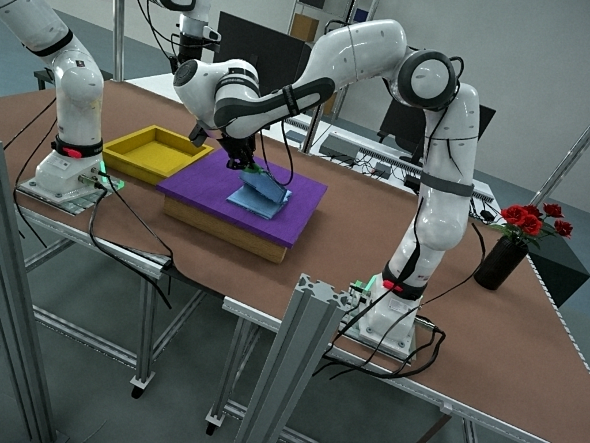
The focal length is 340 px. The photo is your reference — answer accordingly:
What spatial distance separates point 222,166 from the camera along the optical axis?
1.269m

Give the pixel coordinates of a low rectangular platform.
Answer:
(207,211)

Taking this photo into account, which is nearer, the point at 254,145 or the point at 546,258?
the point at 254,145

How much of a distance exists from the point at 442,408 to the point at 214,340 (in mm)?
1104

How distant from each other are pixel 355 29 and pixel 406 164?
1.601m

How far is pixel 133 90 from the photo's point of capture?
1953mm

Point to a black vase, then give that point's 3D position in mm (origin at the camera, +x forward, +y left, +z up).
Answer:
(495, 269), at (1259, -731, -174)

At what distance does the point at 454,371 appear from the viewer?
0.925m

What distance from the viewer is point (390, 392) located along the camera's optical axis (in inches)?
66.67

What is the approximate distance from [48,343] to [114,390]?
0.355 metres

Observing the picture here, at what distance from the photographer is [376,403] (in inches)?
63.88

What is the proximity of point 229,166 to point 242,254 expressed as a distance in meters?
0.279

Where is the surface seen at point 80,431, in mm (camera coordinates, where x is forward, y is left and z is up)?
(1208, 752, -736)

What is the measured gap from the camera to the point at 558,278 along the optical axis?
6.435 ft

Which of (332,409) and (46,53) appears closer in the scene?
(46,53)

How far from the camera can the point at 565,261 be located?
1961mm

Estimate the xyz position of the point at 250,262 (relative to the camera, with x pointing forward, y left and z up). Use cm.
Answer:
(104.9, 13.6, -12.5)

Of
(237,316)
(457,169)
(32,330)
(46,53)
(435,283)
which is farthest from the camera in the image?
(237,316)

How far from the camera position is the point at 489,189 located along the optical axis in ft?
7.794
